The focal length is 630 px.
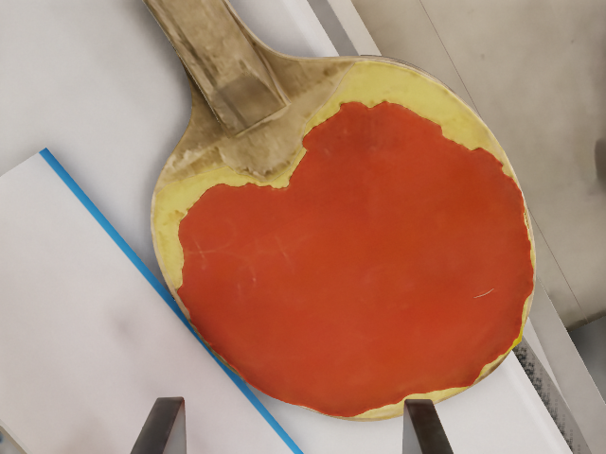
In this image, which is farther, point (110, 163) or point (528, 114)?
point (528, 114)

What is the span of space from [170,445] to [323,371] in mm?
145

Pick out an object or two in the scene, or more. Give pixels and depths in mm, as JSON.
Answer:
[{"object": "red paddle", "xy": [338, 255], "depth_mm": 261}]

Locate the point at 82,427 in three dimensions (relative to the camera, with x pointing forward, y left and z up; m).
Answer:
(0.192, 0.066, -0.060)

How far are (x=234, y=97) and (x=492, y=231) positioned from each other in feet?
0.370

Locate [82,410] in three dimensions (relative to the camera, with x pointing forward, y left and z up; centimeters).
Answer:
(19.6, 6.8, -5.7)

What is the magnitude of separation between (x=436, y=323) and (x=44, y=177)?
172 millimetres

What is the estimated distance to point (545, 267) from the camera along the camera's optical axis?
3.949ft

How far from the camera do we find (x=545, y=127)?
3.604 ft

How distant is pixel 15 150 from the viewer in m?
0.268

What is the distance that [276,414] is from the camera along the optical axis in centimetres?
31.2

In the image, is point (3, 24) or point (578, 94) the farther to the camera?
point (578, 94)

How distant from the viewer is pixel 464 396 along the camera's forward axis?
0.980 ft

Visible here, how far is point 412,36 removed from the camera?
1.057 meters

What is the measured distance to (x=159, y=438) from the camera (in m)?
0.145

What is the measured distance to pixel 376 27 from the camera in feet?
3.466

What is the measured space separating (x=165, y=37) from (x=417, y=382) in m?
0.182

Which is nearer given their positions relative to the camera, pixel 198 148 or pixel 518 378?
pixel 198 148
